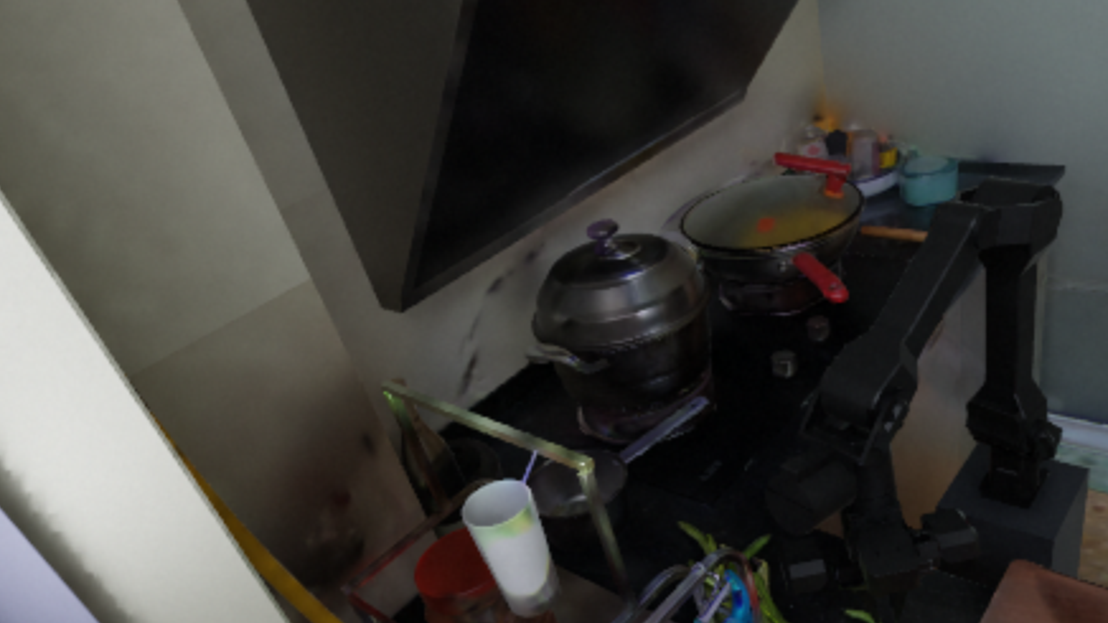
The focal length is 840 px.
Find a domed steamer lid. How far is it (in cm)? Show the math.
Pixel: (616, 273)
Endpoints: (549, 271), (688, 317)
Size in pixels = √((688 − 549)² + (317 − 271)²) = 146 px
True size ≈ 21.6 cm
Distance from the camera = focal length × true size / size in pixels = 840 × 21.6 / 146 = 124.3 cm
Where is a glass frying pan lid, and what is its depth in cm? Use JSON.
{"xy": [778, 222], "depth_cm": 139.4}
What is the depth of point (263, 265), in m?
0.80
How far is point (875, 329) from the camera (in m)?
0.76
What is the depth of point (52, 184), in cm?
65.7
